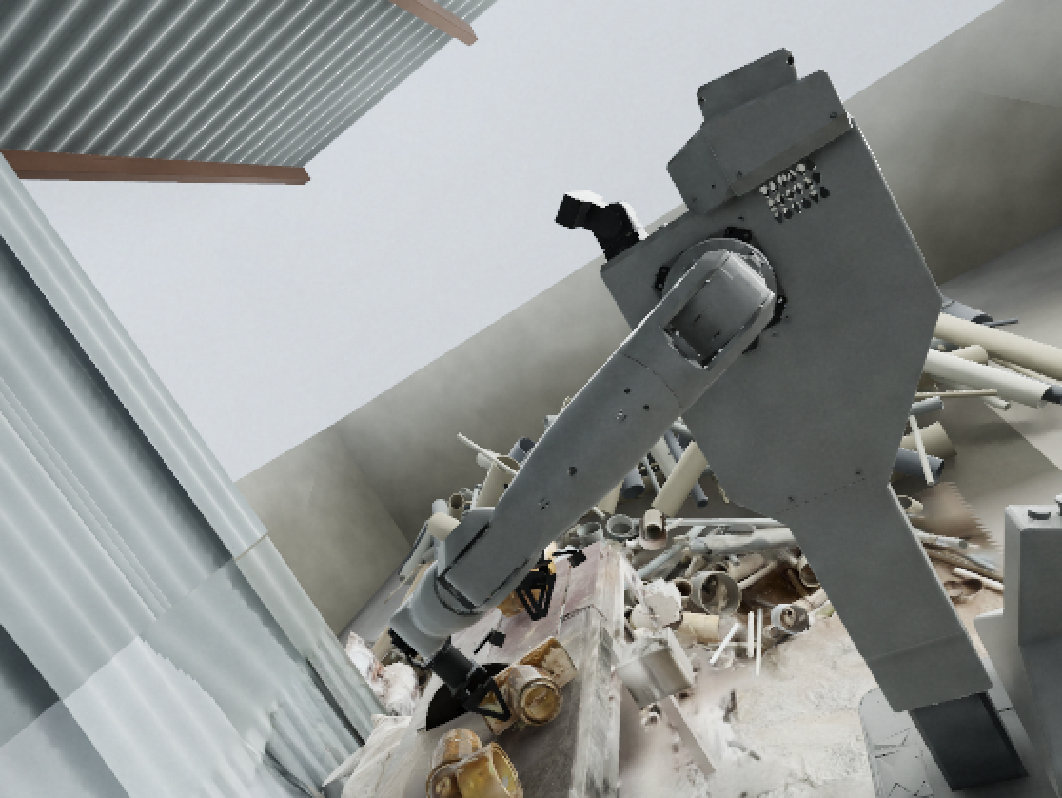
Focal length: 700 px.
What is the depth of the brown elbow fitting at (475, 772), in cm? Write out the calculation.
Actual size ≈ 13.0 cm
Edges: (428, 797), (507, 757)
Size in pixels = √((507 - 428)² + (797 - 757)²) = 89 px
Depth = focal length · actual size / size in pixels = 700 · 13.0 / 89 = 102.2 cm
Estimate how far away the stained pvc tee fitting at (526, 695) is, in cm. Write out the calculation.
Actual size ≈ 18.3 cm
Edges: (487, 725), (572, 661)
Size in pixels = √((572 - 487)² + (725 - 661)²) = 106 px
Depth = focal length · actual size / size in pixels = 700 · 18.3 / 106 = 120.8 cm
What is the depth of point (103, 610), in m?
1.516
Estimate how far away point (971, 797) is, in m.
1.186
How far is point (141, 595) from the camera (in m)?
1.689
